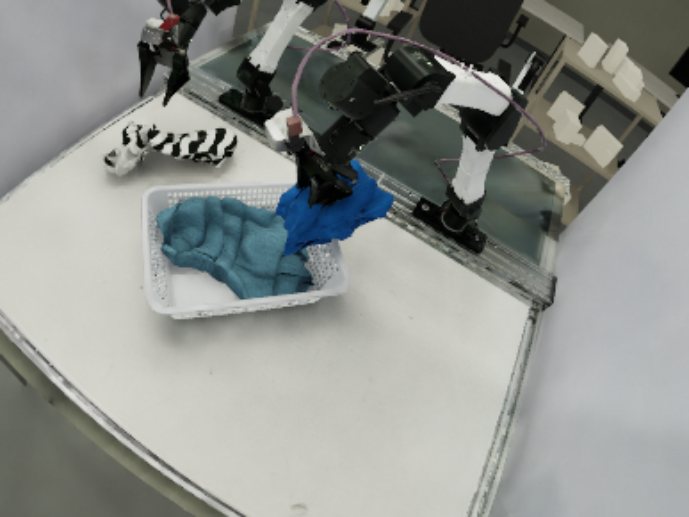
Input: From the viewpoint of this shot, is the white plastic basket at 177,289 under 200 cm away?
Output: Yes.
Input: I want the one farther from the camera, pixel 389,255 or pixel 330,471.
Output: Pixel 389,255.
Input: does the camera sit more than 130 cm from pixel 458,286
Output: No.
